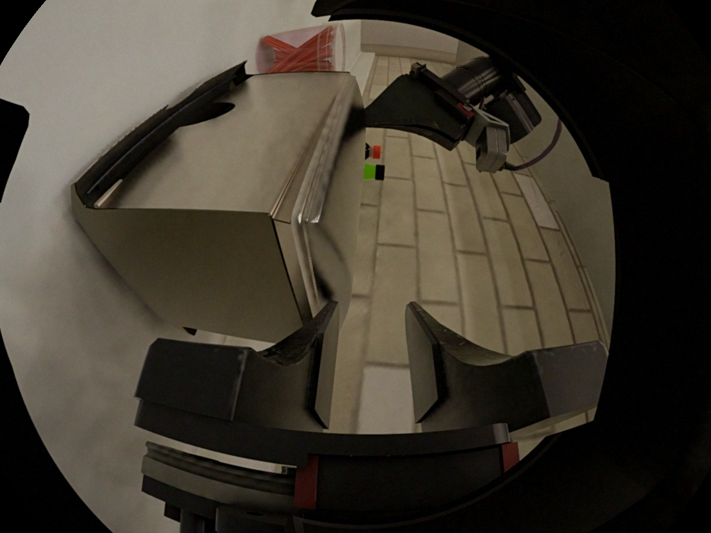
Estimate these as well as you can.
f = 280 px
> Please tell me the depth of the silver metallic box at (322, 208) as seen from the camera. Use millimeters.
114mm
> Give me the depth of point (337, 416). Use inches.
12.5in
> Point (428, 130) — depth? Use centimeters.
29.8cm
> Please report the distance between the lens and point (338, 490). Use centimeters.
2.8cm
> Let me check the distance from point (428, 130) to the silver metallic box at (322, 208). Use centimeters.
24.9cm
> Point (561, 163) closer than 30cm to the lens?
No
